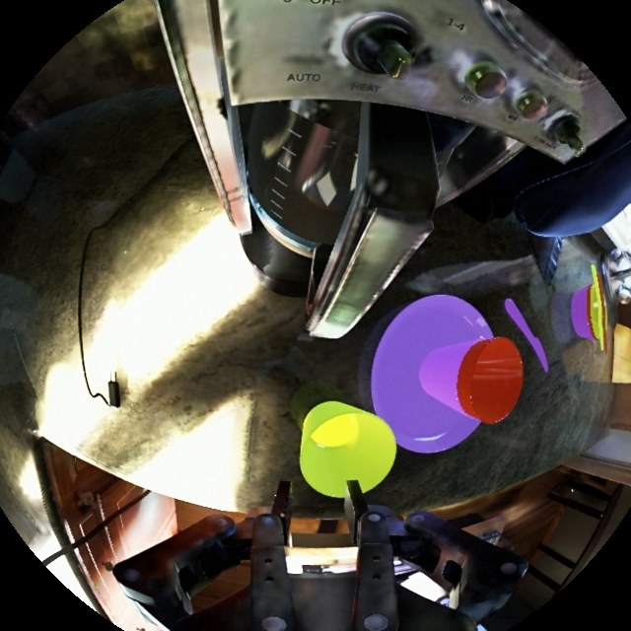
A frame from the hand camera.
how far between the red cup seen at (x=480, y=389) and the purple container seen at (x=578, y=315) 14.6 inches.
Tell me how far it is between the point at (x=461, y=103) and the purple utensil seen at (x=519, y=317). 14.8 inches.
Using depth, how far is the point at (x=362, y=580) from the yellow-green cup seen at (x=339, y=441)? 8.5 inches.
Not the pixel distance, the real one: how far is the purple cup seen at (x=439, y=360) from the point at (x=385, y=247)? 7.6 inches.
